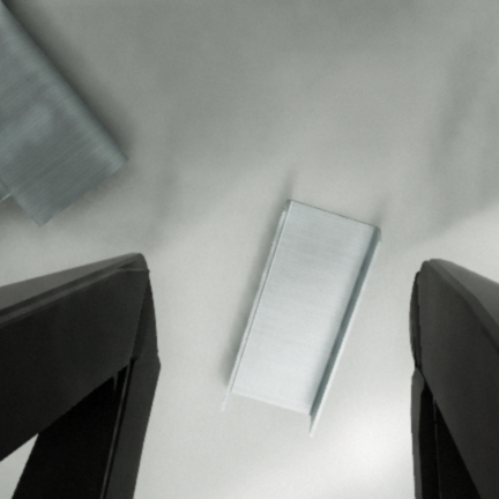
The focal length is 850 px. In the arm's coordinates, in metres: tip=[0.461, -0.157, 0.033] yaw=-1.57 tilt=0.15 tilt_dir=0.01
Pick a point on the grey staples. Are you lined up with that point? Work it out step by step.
Grey staples: at (310, 345)
Where the gripper would land: (290, 266)
Gap right in the picture ≈ 0.003 m
Gap up in the picture ≈ -0.011 m
Picture right, in the arm's axes = (cos(yaw), sin(yaw)) = (cos(-1.57), sin(-1.57)) = (0.001, -1.000)
Picture up, in the arm's axes = (-sin(yaw), cos(yaw)) = (1.000, 0.001)
Move = gap right · picture right + gap up · picture up = 0.003 · (0.001, -1.000) + (-0.011) · (1.000, 0.001) = (-0.011, -0.003) m
Target = tip + move = (0.461, -0.157) + (-0.011, -0.003) = (0.450, -0.160) m
Distance to move = √((-0.011)² + (-0.003)²) = 0.011 m
Lined up (within 0.02 m)? 0.011 < 0.02, so yes
